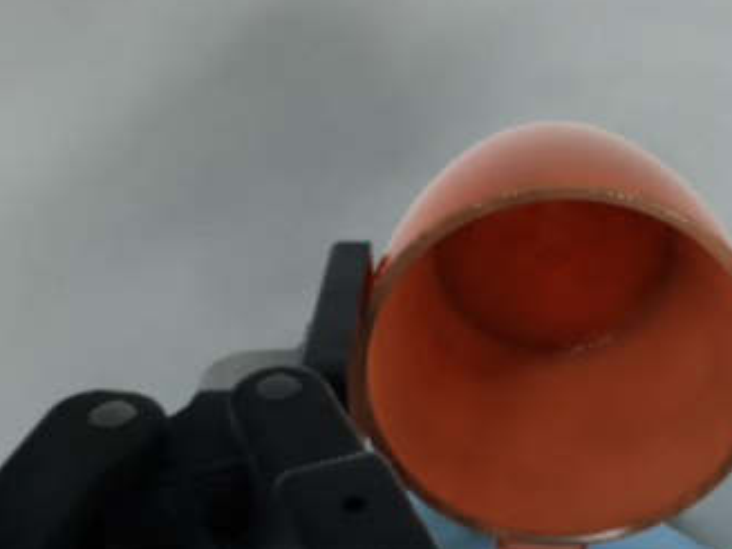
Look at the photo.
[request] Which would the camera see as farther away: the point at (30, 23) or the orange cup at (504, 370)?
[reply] the point at (30, 23)
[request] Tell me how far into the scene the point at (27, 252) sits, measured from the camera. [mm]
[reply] 349 mm
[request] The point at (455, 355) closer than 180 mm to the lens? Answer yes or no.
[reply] no
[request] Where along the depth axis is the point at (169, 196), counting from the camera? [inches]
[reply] 13.3 in
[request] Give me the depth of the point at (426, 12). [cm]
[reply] 31.1 cm
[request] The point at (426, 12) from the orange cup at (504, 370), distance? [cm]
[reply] 10.9 cm
